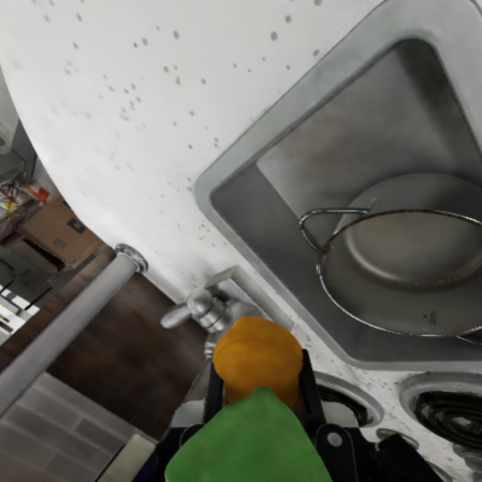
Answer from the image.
i need the depth for the silver pot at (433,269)
~10.3 in
the depth at the tap lever?
~10.2 in
Lateral shift needed to align the end effector with the silver pot?
right 6.4 in
Test item: indicate whether the tap lever is located left or right of the gripper.
left
